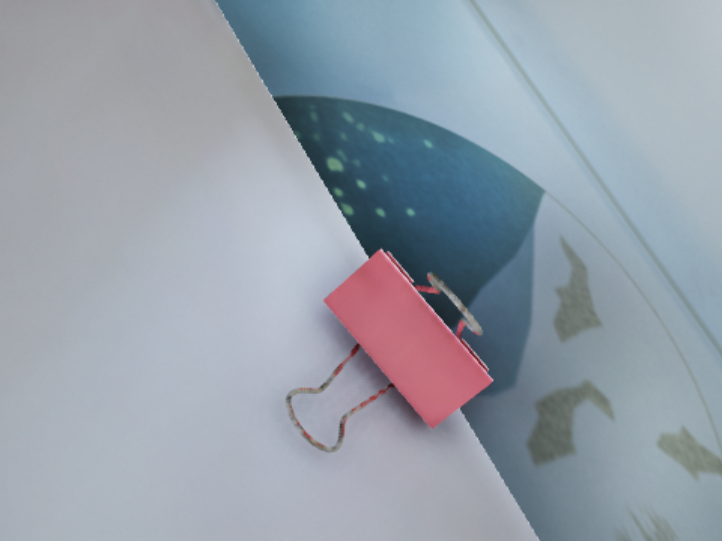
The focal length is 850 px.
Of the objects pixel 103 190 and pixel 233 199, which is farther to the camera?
pixel 233 199

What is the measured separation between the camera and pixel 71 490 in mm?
189

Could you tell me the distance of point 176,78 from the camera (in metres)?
0.272

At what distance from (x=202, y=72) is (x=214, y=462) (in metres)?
0.132

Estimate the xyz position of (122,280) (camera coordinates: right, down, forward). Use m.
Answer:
(-0.062, 0.003, 0.224)

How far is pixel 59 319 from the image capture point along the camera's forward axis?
8.25 inches

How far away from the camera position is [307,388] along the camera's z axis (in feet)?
0.753

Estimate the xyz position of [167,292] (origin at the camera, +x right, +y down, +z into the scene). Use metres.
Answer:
(-0.051, 0.006, 0.229)

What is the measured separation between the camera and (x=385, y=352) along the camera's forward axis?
241 millimetres

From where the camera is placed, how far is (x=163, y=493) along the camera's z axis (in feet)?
0.653

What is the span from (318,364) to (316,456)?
0.027 m

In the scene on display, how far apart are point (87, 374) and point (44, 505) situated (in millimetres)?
33

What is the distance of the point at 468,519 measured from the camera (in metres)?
0.236

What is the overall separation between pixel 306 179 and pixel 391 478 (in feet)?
0.330

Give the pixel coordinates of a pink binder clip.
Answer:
(447, 367)

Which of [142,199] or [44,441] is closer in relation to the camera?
[44,441]

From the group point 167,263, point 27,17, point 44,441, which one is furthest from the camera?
point 27,17

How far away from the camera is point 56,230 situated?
8.75 inches
